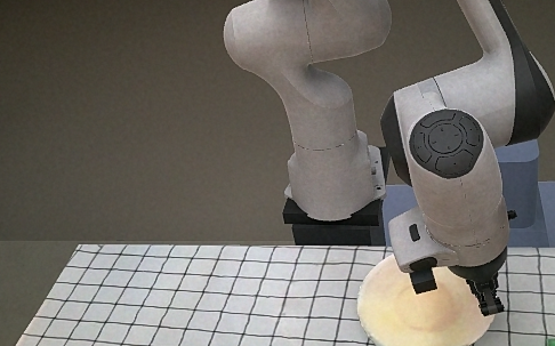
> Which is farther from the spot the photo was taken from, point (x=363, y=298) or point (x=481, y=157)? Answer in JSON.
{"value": "point (x=363, y=298)"}
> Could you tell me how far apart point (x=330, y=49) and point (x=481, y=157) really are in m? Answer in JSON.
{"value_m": 0.424}
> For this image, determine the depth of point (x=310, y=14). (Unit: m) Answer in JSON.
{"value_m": 0.957}
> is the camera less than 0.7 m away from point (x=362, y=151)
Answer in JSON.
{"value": false}
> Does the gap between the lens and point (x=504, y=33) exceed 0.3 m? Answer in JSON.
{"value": true}
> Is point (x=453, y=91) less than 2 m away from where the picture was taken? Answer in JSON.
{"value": true}
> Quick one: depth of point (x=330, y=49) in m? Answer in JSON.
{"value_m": 0.979}
